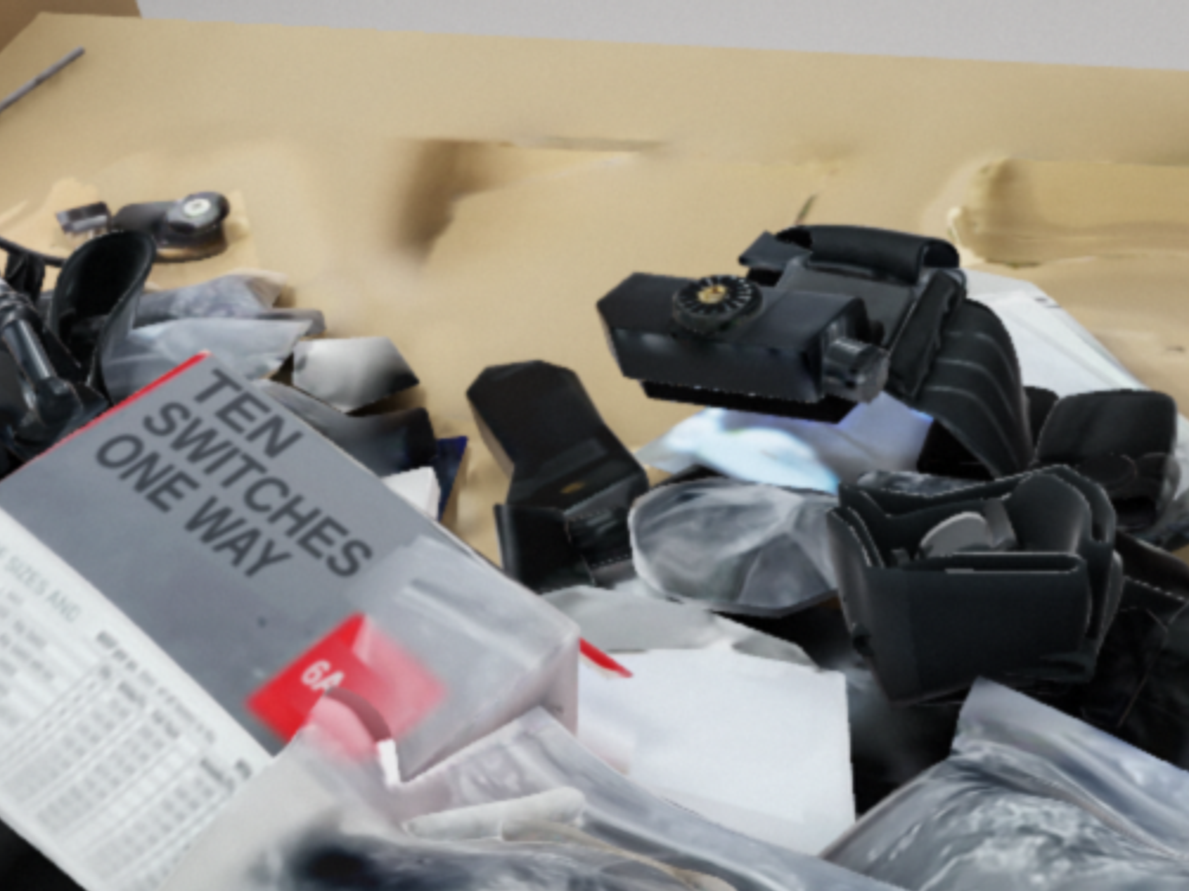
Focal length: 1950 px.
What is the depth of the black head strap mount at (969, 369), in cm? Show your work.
True span ≈ 14.0 cm
Endpoints: (641, 272), (1176, 431)
Span in the image = √((1176 - 641)² + (431 - 272)²) = 558 px
Depth = focal length × true span / span in the image = 1950 × 14.0 / 558 = 48.9 cm
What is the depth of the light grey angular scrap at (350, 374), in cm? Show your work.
True span ≈ 3.6 cm
Endpoints: (293, 377), (411, 371)
Span in the image = √((411 - 293)² + (377 - 371)²) = 118 px
Depth = focal length × true span / span in the image = 1950 × 3.6 / 118 = 59.5 cm
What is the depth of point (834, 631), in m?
0.478
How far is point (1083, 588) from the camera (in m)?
0.369
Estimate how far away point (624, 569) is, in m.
0.488
